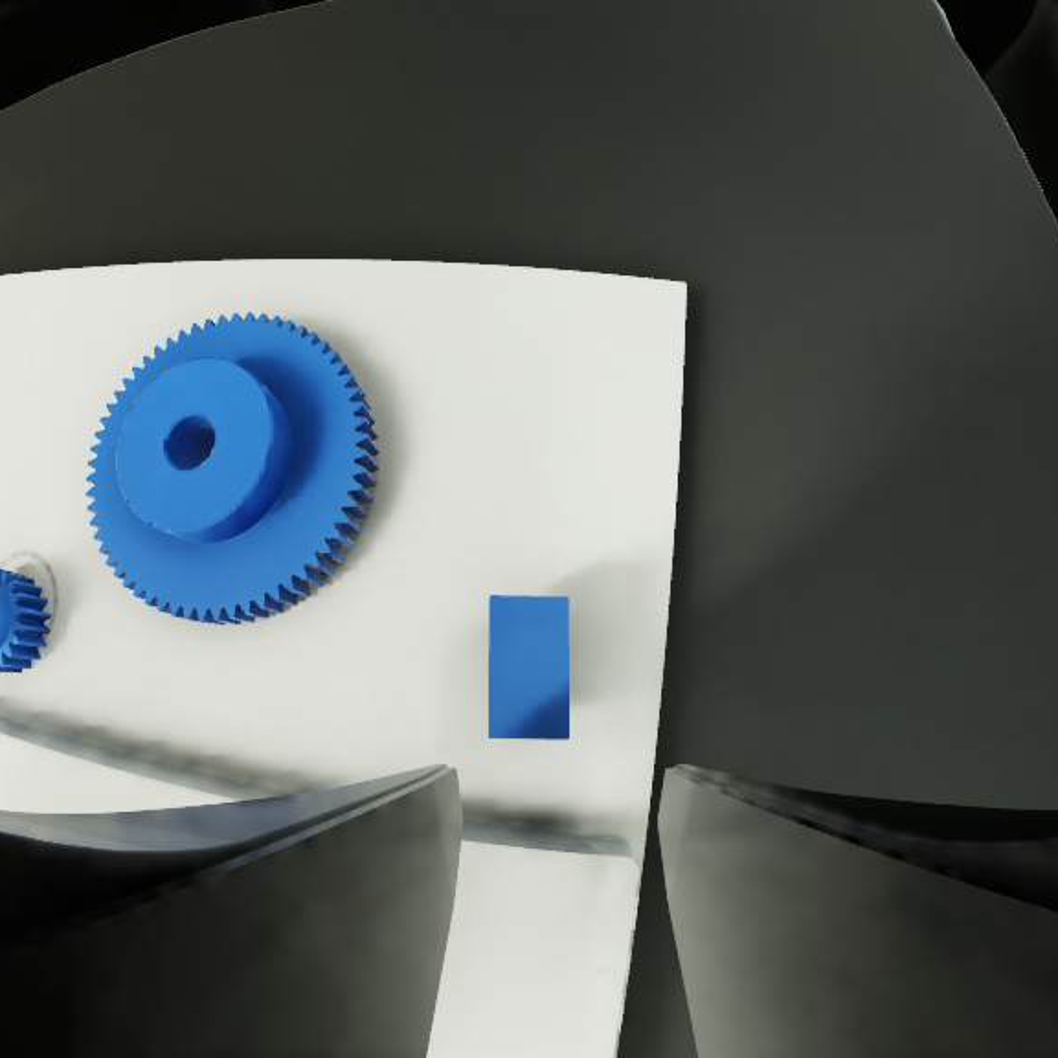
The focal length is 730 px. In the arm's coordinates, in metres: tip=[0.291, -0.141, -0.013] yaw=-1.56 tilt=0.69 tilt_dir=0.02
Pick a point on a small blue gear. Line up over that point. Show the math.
Small blue gear: at (6, 618)
Where the gripper would land: (560, 762)
Gap right in the picture ≈ -0.114 m
Gap up in the picture ≈ 0.022 m
Picture right, in the arm's axes = (cos(yaw), sin(yaw)) = (cos(-1.56), sin(-1.56)) = (0.011, -1.000)
Picture up, in the arm's axes = (-sin(yaw), cos(yaw)) = (1.000, 0.011)
Move = gap right × picture right + gap up × picture up = -0.114 × (0.011, -1.000) + 0.022 × (1.000, 0.011) = (0.021, 0.114) m
Goal = tip + move = (0.291, -0.141) + (0.021, 0.114) = (0.312, -0.027) m
Distance to move = √(0.021² + 0.114²) = 0.116 m
Lined up before the move (within 0.02 m)? 0.116 ≥ 0.02, so no
